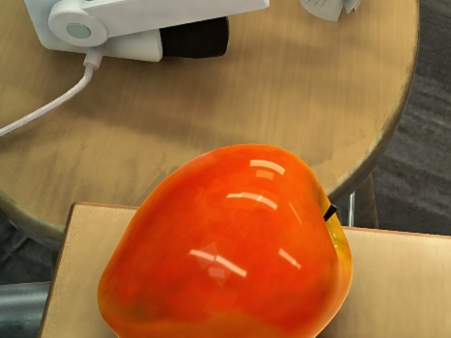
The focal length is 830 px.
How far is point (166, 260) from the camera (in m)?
0.267
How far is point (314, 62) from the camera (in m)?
0.534
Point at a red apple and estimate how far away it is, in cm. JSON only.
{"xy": [218, 218], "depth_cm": 26.5}
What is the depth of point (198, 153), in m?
0.479
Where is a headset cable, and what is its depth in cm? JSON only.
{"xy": [89, 63], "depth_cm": 48.1}
